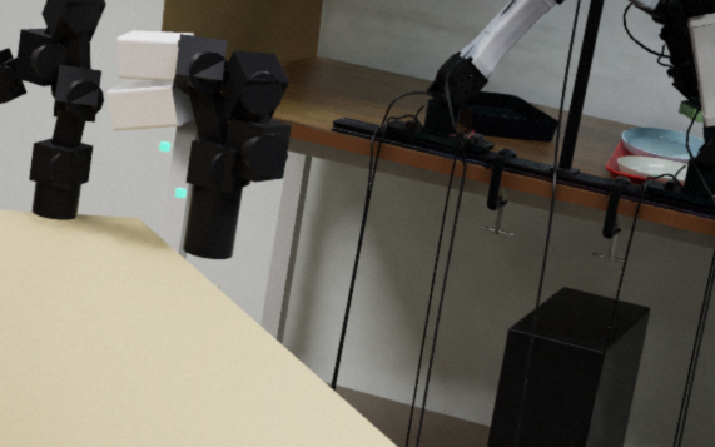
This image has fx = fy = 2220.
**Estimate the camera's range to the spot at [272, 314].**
504 cm

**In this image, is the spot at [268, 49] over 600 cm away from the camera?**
no

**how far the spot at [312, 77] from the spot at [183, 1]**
50 cm

